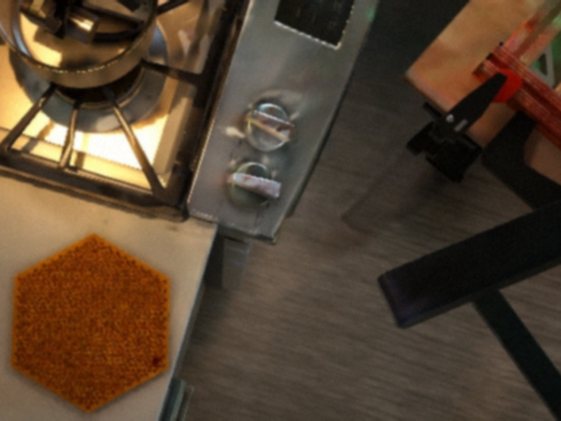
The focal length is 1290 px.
the range knob at 255,194 vs the surface at 260,320 nearer camera - The range knob at 255,194
camera-nearest of the surface at 403,371 and the orange hexagonal slab at 108,317 - The orange hexagonal slab at 108,317
the surface at 176,290 depth - 141 cm
the surface at 58,166 camera distance - 138 cm
